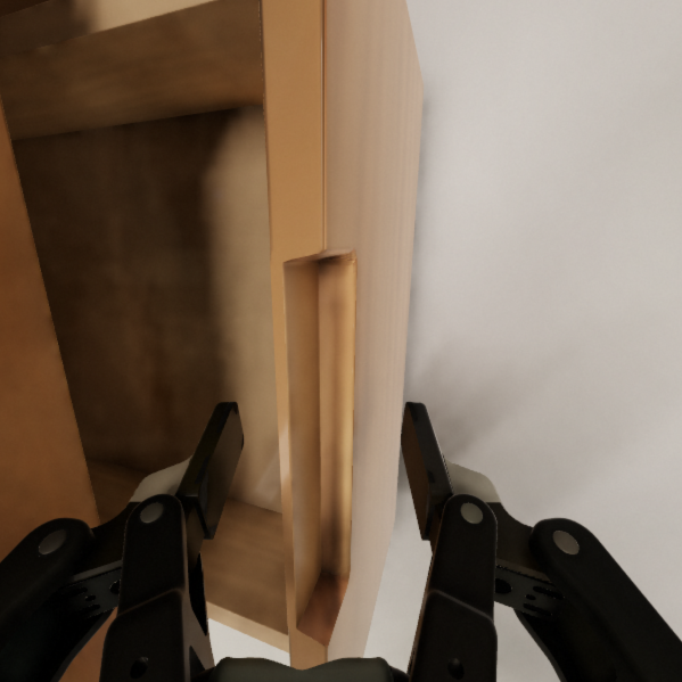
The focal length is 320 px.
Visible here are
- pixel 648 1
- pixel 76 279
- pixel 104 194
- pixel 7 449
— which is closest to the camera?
pixel 7 449

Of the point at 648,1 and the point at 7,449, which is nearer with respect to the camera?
the point at 7,449

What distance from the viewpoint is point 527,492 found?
0.24 m

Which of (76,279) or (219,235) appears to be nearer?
(219,235)

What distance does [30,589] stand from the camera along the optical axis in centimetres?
6.2

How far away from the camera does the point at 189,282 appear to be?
0.21 meters

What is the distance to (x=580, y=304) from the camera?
20.0 centimetres

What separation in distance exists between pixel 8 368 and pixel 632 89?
0.30 meters

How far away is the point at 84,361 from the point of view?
26.3cm

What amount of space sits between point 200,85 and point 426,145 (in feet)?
0.43

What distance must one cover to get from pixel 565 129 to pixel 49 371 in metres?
0.27

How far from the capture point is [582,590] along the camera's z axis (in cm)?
6.3

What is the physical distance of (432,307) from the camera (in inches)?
9.00

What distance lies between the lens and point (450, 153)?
0.20 metres

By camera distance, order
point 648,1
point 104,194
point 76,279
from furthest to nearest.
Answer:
1. point 76,279
2. point 104,194
3. point 648,1

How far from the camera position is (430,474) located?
0.09 m

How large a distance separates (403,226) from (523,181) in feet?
0.30

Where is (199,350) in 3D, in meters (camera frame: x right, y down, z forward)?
(-0.098, 0.006, 0.221)

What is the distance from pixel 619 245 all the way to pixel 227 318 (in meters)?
0.24

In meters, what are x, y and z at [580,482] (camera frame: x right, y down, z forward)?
(0.170, 0.100, 0.230)

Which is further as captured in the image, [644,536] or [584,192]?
[644,536]

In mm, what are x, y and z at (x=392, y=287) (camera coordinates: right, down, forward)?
(24, -25, 149)

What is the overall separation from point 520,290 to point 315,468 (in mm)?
178
